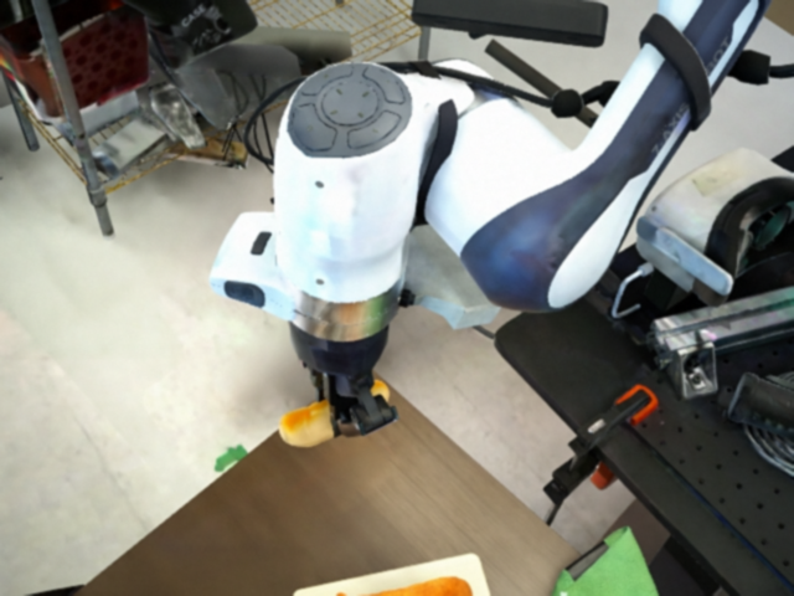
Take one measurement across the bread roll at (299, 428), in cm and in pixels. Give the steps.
Physical size ≈ 4.2 cm
Opposite edges: (281, 435), (329, 418)
Size in the image = √((329 - 281)² + (435 - 418)²) = 51 px
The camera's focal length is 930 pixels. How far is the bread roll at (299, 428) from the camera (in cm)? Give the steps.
Distance from the camera = focal length × physical size / size in the image = 930 × 4.2 / 51 = 76.6 cm
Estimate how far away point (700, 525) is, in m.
0.88
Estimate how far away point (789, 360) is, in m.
0.98
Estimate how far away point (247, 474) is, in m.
0.90
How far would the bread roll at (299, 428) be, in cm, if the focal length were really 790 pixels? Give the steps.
Distance from the camera = focal length × physical size / size in the image = 790 × 4.2 / 51 = 65.1 cm
